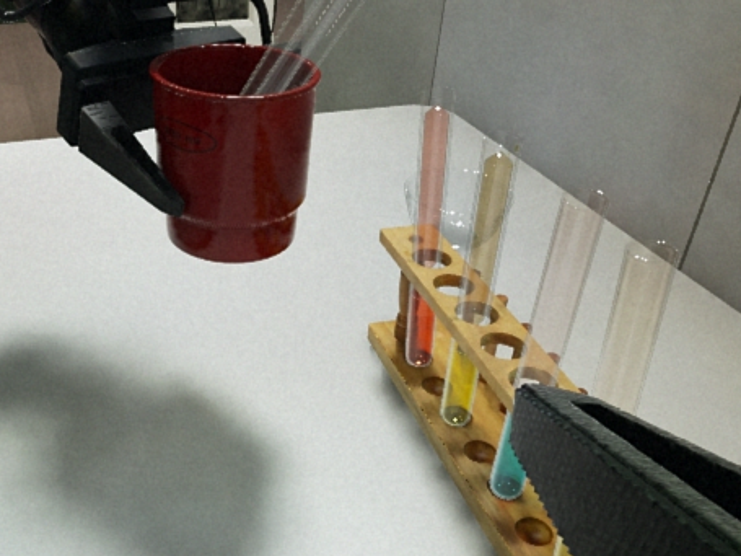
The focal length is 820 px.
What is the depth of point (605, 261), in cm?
65.4
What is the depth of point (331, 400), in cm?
50.4
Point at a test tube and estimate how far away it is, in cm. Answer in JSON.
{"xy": [627, 357], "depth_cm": 30.2}
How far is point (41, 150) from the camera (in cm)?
80.8
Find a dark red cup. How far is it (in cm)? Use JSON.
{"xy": [233, 173], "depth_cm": 37.8}
